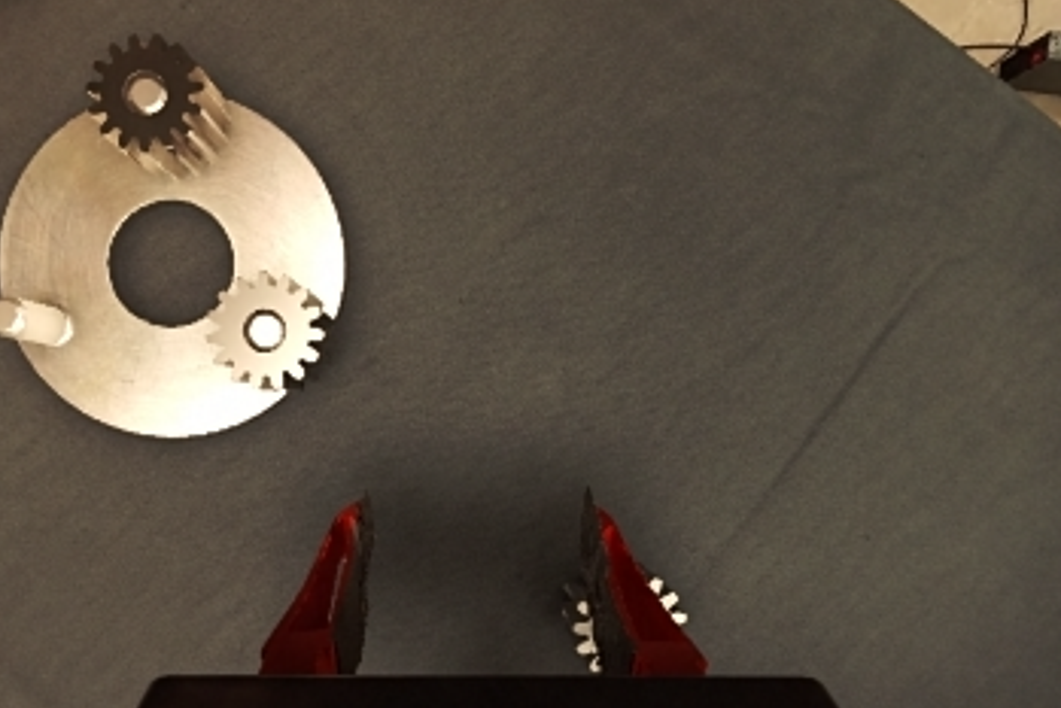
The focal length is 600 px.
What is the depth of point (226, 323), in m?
0.214
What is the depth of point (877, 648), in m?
0.248
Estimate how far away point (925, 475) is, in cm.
24.7
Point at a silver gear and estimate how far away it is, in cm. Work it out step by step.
Location: (299, 360)
Endpoints: (231, 295), (315, 379)
Span in the image = sqrt((315 - 231)**2 + (379 - 295)**2) = 119 px
Physical span ~ 4.2 cm
Distance from the camera = focal length * physical span / span in the image = 600 * 4.2 / 119 = 21.2 cm
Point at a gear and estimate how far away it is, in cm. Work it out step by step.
Location: (156, 141)
Endpoints: (118, 147), (200, 65)
Span in the image = sqrt((200 - 118)**2 + (147 - 65)**2) = 116 px
Physical span ~ 4.1 cm
Distance from the camera = focal length * physical span / span in the image = 600 * 4.1 / 116 = 21.2 cm
